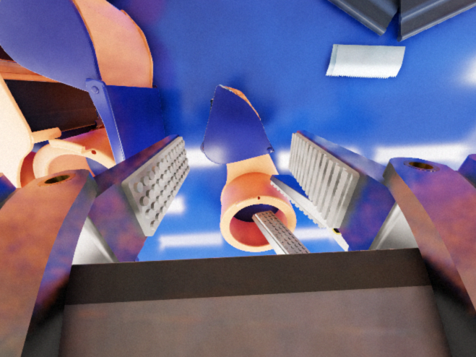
How long is the serrated tape dispenser blade seen at (x=381, y=62) physically? Roughly is fine. Reply in plain English.
5 cm.
